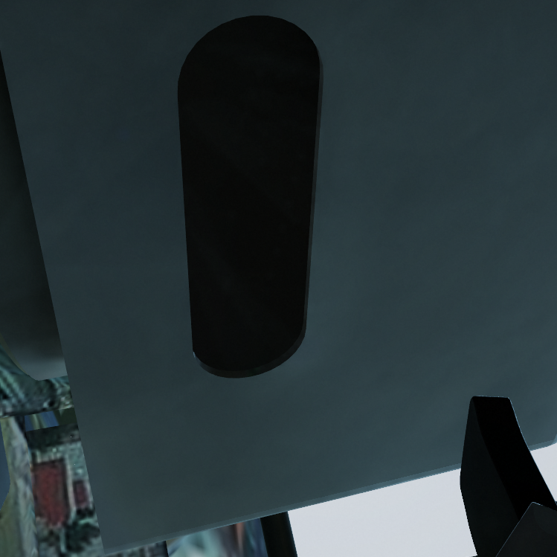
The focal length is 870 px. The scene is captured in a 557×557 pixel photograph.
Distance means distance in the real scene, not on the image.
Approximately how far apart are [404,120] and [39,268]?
108 millimetres

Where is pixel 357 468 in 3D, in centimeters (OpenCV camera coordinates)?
(2.5, 6.1, 27.8)

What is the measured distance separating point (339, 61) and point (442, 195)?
0.159ft

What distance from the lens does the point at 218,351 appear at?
1.125 ft

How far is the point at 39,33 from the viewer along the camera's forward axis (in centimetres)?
15.2

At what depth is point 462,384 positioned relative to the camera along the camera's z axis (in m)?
0.263

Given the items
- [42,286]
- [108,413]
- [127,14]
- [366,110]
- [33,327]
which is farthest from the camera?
[33,327]

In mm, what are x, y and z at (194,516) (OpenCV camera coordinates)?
(-26, 74, 270)

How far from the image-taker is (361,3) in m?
0.167

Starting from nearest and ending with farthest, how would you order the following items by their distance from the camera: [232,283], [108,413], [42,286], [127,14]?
[127,14] → [108,413] → [42,286] → [232,283]

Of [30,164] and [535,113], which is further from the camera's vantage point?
[535,113]

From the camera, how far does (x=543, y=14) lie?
182 millimetres

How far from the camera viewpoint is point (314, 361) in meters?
0.235

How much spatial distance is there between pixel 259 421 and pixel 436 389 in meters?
0.055

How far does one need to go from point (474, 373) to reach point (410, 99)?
0.105m

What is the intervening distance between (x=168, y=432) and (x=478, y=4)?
134 mm

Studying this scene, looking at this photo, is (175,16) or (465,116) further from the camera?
(465,116)

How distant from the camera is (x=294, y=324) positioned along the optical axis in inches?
13.96

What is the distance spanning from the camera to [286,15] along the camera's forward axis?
0.164 m

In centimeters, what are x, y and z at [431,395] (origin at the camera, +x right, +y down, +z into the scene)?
(4.6, 3.5, 26.2)

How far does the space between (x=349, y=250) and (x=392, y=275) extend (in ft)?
0.054

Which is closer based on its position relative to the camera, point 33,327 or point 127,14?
point 127,14

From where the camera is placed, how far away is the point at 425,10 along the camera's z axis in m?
0.173
